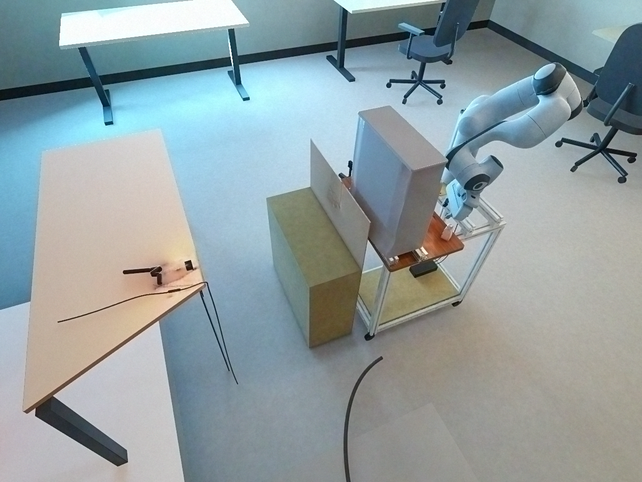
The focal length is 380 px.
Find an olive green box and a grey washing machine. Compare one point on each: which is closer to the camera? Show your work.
Olive green box: at (326, 254), depth: about 179.2 cm
Grey washing machine: at (407, 196), depth: about 129.3 cm
Depths: 129.3 < 179.2
Closer: grey washing machine
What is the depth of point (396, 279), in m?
2.267
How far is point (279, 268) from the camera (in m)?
2.298
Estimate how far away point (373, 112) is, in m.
1.434
